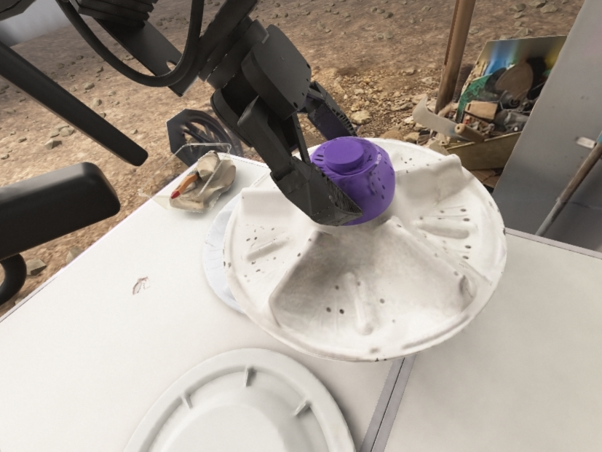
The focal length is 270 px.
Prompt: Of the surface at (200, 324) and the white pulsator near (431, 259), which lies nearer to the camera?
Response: white pulsator near (431, 259)

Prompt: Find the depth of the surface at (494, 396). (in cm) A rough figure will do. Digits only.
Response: 27

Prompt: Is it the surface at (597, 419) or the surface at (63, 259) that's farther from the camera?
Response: surface at (63, 259)

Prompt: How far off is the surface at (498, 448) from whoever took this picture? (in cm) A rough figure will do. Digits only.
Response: 25

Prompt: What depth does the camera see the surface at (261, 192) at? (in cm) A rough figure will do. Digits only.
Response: 33

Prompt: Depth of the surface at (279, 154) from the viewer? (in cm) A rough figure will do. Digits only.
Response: 19

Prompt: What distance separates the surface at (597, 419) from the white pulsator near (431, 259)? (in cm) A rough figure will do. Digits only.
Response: 24

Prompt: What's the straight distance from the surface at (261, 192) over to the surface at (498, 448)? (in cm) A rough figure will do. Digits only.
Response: 36

